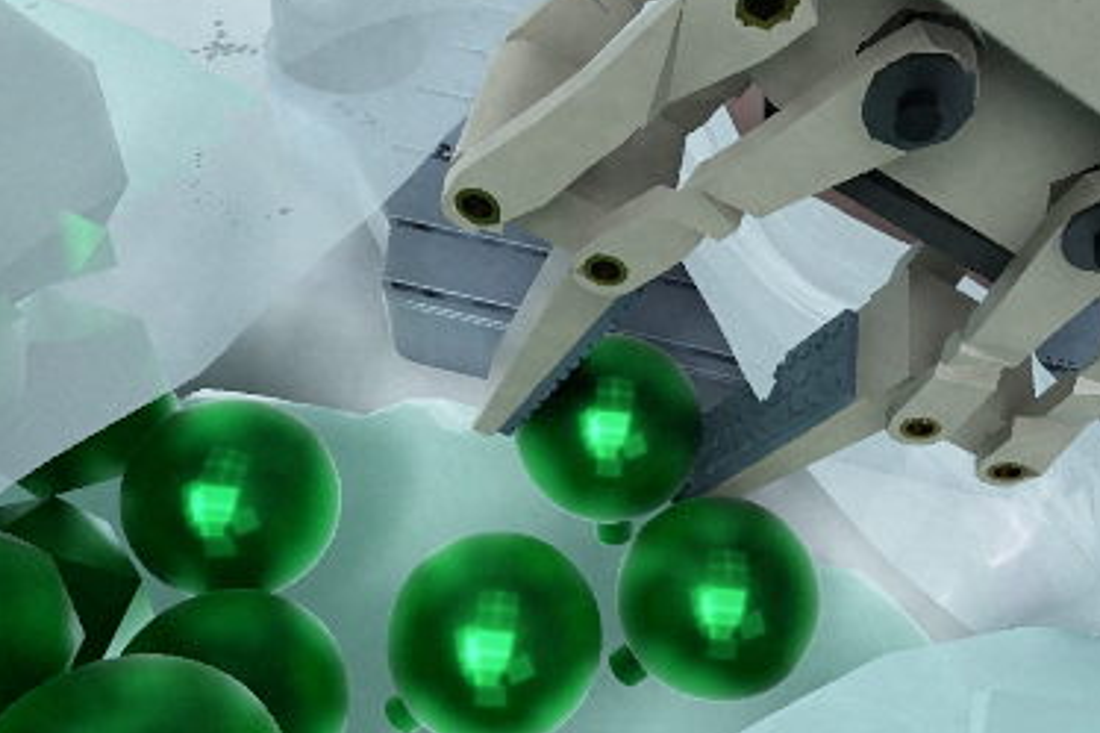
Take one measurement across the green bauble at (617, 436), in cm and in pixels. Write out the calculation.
Physical span ≈ 3.7 cm
Opposite edges: (553, 506), (682, 367)
Apparent span = √((682 − 553)² + (506 − 367)²) = 190 px
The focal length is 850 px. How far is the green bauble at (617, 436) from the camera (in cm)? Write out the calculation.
Distance from the camera = focal length × physical span ÷ apparent span = 850 × 3.7 ÷ 190 = 16.6 cm
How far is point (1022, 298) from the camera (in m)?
0.104
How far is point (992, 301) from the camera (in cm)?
10.7
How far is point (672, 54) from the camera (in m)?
0.085
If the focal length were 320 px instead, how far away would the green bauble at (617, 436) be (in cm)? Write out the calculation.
Distance from the camera = focal length × physical span ÷ apparent span = 320 × 3.7 ÷ 190 = 6.2 cm
